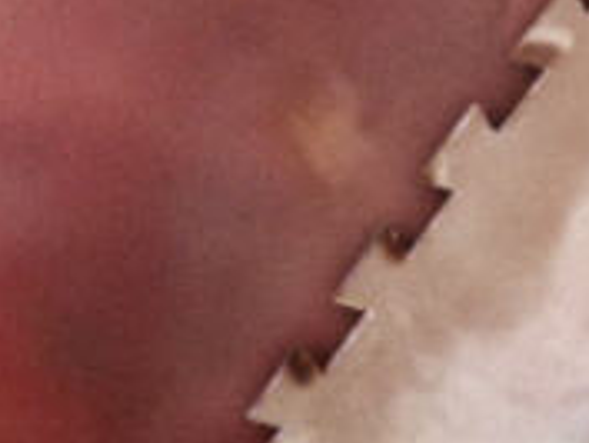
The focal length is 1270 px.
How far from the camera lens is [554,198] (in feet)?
1.835

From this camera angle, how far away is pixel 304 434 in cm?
56.1

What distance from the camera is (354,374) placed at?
0.559 m

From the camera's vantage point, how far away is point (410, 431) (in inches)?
22.43

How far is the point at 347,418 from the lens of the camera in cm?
56.3

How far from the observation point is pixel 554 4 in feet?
1.783

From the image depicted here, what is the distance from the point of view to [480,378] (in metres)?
0.570
